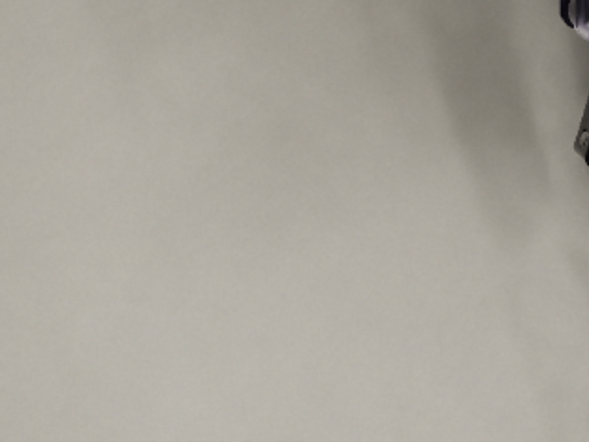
Question: the depth at point (61, 108)? I need it in millimeters. Reply in plain English.
Answer: About 423 mm from the camera.

Question: How far away does point (14, 32) sit from the point where this was shot? I need it in millimeters. Reply in plain English.
Answer: 430 mm.

Question: Using depth, how far is point (14, 32) from point (300, 38)? I need it in millimeters. Reply in plain English.
Answer: Estimated: 109 mm.

Question: Give me the depth of point (403, 350). I need it in millimeters. Reply in plain English.
Answer: Its depth is about 394 mm.

Question: the depth at point (300, 38)? I need it in millimeters. Reply in plain English.
Answer: I'd estimate 414 mm.

Question: Guess how far point (38, 81) is from the lens. I need it in millimeters. Reply in plain English.
Answer: It's 426 mm away.

Question: What is the Euclidean distance between point (61, 108) and point (403, 350)? I need it in millimeters. Reply in plain English.
Answer: 157 mm

